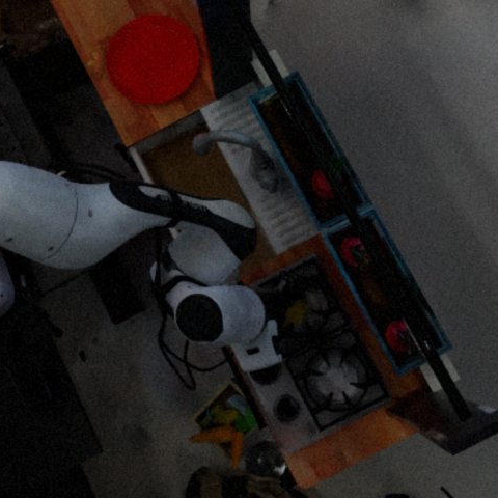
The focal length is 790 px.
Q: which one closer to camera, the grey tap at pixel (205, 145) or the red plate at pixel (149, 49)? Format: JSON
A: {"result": "grey tap"}
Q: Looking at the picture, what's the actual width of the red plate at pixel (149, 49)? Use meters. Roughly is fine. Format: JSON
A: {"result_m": 0.2}
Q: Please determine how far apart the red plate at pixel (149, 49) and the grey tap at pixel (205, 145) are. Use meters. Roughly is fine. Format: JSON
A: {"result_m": 0.3}
